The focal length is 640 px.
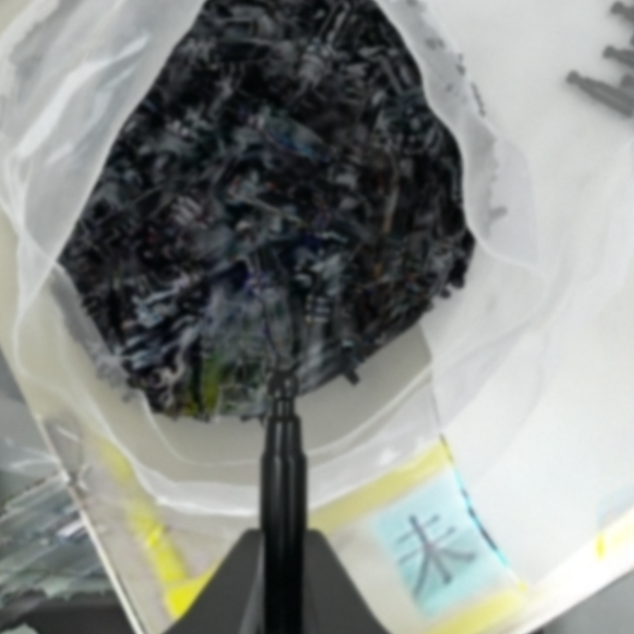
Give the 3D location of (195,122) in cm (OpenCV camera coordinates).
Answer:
(-4.8, -7.5, 25.3)

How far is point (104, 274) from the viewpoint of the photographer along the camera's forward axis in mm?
259

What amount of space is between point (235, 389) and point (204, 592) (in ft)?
0.605

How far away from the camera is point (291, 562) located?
0.339 feet

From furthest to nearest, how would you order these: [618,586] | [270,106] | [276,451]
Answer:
[618,586]
[270,106]
[276,451]

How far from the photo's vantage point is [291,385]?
0.101 m

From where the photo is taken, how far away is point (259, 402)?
0.267 meters

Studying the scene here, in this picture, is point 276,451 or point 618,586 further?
point 618,586

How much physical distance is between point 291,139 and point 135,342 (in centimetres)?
10.0

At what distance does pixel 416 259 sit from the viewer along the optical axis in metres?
0.261

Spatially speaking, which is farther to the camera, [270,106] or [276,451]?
[270,106]

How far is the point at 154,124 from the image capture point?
0.255m

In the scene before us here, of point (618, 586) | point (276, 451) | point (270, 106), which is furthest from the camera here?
point (618, 586)

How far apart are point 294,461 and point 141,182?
0.602 ft

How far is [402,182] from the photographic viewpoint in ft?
0.836

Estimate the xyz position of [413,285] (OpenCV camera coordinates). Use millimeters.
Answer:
(38, -12, 265)

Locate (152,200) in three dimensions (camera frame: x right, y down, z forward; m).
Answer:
(-0.065, -0.046, 0.252)

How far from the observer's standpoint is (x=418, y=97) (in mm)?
256

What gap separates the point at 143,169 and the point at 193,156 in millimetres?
20

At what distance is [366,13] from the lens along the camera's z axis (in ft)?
0.879

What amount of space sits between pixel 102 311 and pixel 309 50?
0.131m

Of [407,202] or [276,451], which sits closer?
[276,451]

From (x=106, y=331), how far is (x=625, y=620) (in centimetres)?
93.6
